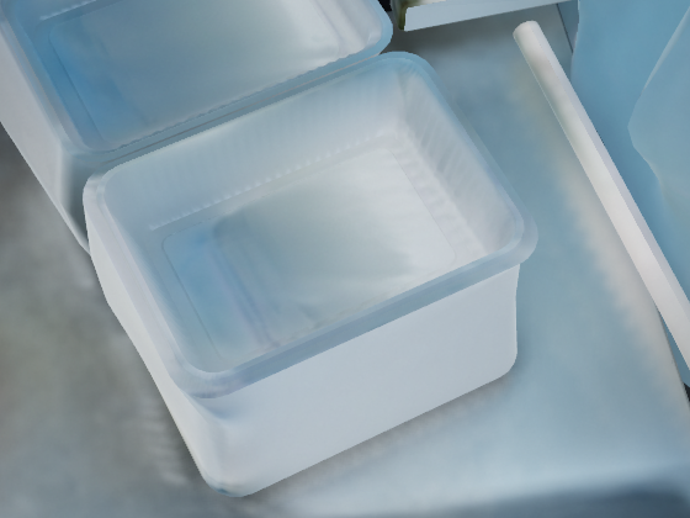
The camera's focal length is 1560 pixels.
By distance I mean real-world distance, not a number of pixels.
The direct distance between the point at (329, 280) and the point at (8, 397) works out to 7.8 inches.
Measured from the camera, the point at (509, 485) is 31.5 inches away.
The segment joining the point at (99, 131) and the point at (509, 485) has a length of 10.8 inches.
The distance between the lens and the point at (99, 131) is 30.0 inches.
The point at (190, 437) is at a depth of 29.9 inches.
